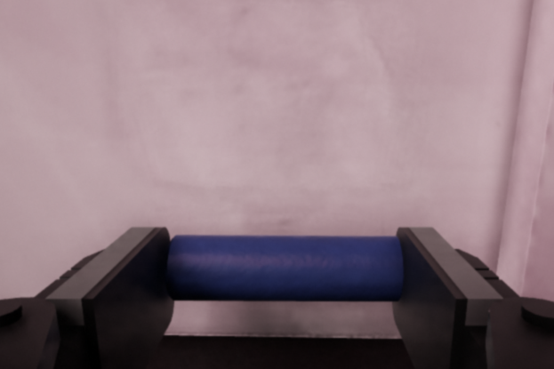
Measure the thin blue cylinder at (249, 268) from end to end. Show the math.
Actual span ≈ 4.8 cm
Opposite edges: (165, 268), (403, 268)
Apparent span = 403 - 165 = 238 px
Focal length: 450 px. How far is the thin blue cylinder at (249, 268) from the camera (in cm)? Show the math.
Depth = focal length × actual span / apparent span = 450 × 4.8 / 238 = 9.1 cm
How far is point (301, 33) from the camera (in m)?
0.11
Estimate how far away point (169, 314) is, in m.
0.10
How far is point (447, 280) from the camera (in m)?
0.07
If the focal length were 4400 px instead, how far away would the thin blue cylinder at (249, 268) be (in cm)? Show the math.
Depth = focal length × actual span / apparent span = 4400 × 4.8 / 238 = 88.7 cm
